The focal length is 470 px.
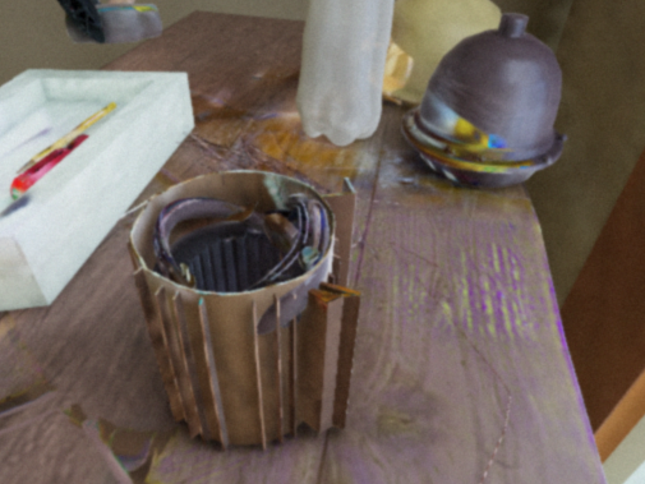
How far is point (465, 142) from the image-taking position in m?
0.532

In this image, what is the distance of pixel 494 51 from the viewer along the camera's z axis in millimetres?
502

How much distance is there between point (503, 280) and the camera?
17.35 inches

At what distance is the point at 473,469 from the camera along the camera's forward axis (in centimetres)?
30.2

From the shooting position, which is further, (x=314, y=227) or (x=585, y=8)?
(x=585, y=8)

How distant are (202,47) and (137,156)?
0.509 meters

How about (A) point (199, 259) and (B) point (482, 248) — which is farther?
(B) point (482, 248)

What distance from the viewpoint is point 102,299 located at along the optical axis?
403mm

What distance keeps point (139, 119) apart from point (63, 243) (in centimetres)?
17.1

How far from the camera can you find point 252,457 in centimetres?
30.2

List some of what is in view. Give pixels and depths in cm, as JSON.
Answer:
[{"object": "translucent white bottle", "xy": [340, 111], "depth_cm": 58.8}, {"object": "dark purplish-grey dome", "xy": [500, 128], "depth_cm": 51.5}, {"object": "brown slatted cylinder", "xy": [254, 233], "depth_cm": 31.3}]

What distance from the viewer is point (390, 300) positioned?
41.5 cm

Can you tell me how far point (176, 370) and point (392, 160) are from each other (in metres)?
0.424

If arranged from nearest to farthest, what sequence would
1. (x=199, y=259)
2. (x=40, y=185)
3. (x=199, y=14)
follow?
(x=199, y=259)
(x=40, y=185)
(x=199, y=14)

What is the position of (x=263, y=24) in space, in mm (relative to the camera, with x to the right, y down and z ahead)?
(-132, -489, 1070)

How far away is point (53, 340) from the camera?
36.8cm

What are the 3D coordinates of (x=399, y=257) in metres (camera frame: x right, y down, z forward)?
(0.074, 0.015, 0.461)

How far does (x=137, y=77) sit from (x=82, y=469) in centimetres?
46.9
